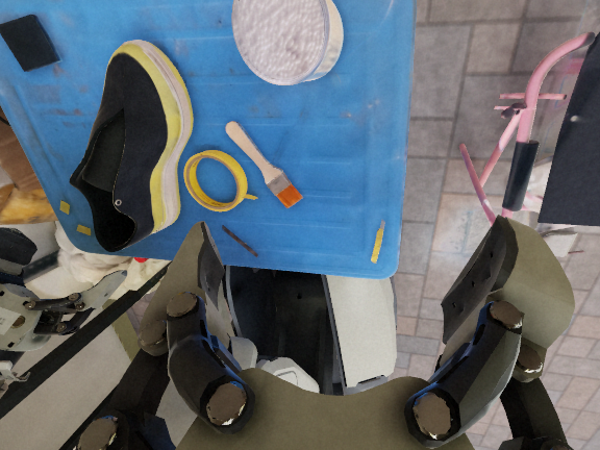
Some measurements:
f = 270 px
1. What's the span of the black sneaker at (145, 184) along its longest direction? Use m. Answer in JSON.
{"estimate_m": 0.266}
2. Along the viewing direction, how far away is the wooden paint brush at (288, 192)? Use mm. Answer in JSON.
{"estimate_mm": 384}
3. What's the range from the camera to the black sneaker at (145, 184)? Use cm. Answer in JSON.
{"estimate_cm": 34.5}
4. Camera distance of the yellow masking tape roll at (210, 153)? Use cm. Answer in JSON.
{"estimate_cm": 36.3}
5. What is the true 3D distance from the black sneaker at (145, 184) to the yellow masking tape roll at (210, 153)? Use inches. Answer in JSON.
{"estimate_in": 3.6}
